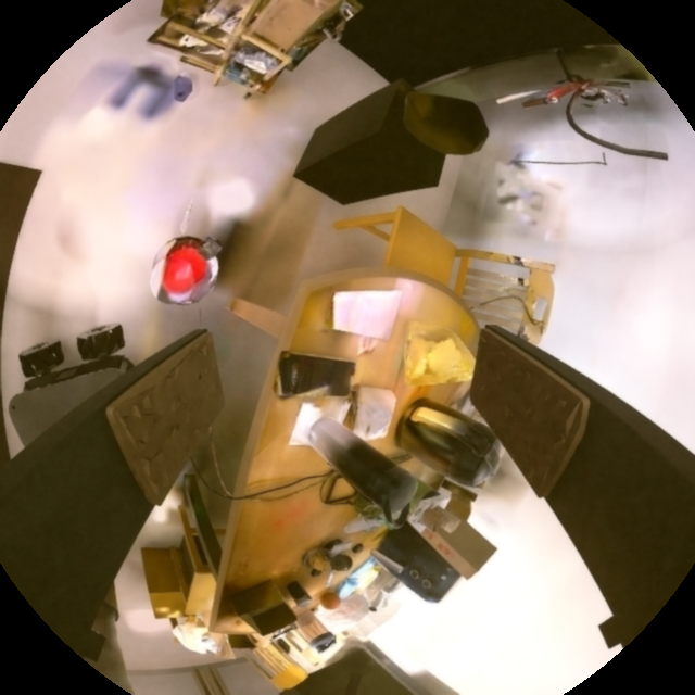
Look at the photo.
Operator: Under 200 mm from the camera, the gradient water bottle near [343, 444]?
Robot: no
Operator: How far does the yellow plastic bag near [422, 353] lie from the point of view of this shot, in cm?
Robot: 50.6 cm
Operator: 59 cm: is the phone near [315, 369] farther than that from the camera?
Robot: no
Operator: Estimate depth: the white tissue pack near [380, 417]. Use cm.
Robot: 51.8 cm
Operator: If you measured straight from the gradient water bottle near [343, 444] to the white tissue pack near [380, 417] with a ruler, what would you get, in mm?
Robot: 109 mm
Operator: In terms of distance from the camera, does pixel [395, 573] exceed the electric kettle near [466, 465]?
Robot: yes
